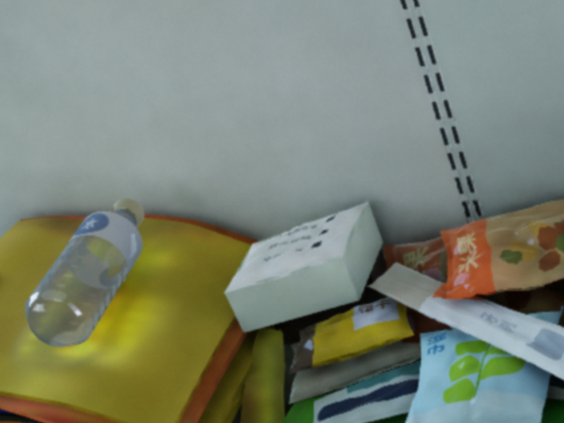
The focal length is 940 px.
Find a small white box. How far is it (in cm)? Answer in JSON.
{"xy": [331, 269], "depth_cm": 78.3}
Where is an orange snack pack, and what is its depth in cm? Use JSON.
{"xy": [522, 253], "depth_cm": 72.9}
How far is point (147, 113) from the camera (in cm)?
87.3
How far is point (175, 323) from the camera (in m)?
0.81
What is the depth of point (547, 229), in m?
0.74
